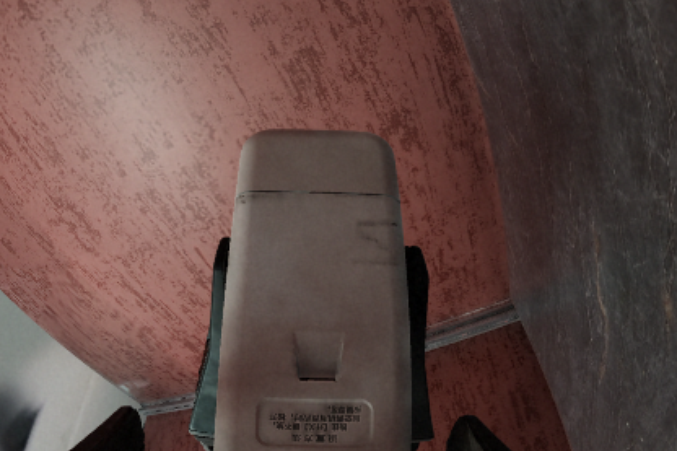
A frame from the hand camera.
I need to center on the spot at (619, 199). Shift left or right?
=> right
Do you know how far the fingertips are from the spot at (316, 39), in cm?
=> 44.2
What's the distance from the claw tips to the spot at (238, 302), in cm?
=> 4.1
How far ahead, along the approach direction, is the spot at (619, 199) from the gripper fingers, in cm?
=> 14.0
